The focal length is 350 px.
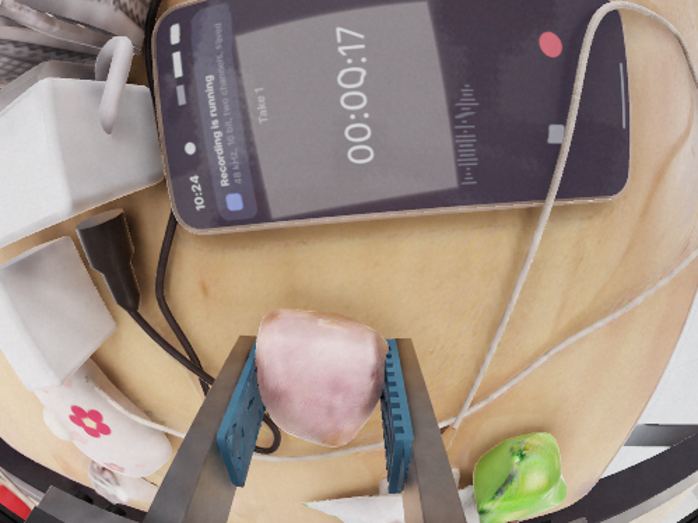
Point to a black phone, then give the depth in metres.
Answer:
(472,49), 0.085 metres

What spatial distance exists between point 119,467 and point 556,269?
238 millimetres

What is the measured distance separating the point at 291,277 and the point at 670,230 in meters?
0.17

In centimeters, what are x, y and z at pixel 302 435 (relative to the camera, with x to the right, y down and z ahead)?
(-1.5, 5.8, 10.6)

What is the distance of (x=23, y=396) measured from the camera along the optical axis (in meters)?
0.17

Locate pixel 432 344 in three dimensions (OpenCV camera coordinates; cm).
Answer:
(3.3, 3.4, 13.5)

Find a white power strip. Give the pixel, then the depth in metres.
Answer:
(72, 132), 0.062 metres

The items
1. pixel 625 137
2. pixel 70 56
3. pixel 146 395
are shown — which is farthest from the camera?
pixel 146 395

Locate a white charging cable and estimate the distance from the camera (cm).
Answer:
(558, 168), 9.4 cm

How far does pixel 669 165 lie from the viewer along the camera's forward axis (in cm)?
10.4

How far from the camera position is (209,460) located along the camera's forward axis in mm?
63

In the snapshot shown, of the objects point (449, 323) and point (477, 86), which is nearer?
point (477, 86)

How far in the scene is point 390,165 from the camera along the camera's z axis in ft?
0.33

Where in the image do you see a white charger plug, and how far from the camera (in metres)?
(46,343), 0.093 metres

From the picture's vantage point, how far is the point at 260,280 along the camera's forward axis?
125mm

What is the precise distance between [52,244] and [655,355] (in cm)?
30.7

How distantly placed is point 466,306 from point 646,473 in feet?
1.10

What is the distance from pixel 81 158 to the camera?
0.07 m

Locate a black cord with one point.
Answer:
(101, 245)

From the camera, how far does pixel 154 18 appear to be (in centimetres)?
8.5

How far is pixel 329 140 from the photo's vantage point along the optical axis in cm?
9.6

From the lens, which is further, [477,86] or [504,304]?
[504,304]
